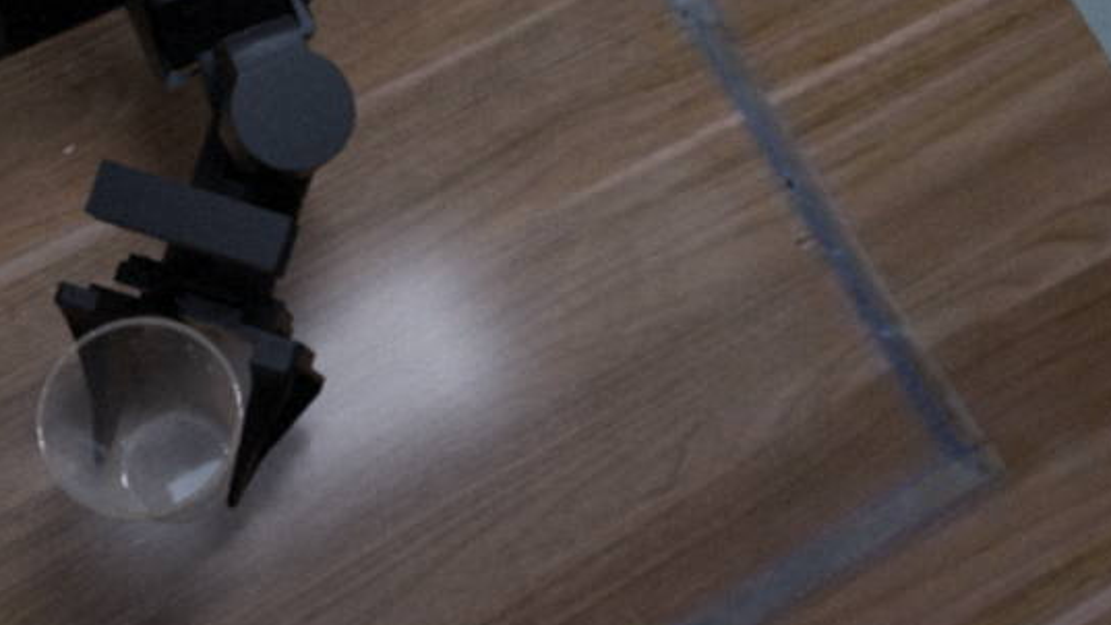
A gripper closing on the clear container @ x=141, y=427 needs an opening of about 95 mm.
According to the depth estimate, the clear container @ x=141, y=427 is 1027 mm from the camera.
